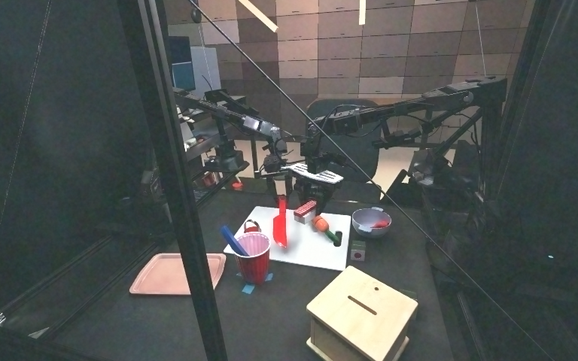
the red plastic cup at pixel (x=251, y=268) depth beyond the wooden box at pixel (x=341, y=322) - 7 in.
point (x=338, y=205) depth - 41 in.
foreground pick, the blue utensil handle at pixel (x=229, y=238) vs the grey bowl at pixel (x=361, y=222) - The blue utensil handle.
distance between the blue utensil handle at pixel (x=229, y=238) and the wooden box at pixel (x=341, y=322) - 12 in.
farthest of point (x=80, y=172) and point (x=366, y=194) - Point (x=366, y=194).
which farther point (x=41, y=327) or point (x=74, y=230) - Point (x=74, y=230).
